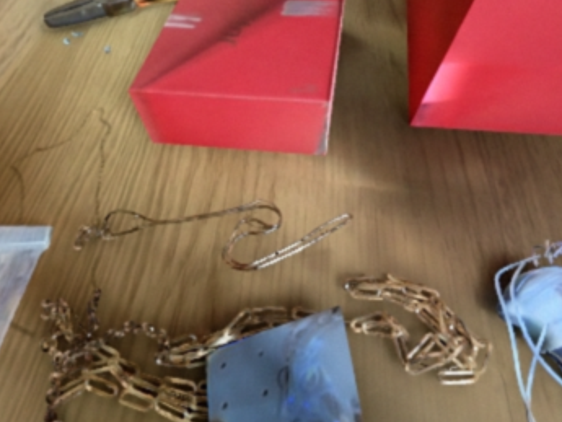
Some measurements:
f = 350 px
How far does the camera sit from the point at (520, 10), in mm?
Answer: 129
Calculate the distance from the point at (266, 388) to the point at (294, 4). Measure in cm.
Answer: 18.7
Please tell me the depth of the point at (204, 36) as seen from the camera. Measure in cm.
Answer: 18.1
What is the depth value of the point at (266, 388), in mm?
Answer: 115
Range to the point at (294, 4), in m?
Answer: 0.190
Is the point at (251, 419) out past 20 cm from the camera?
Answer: No.
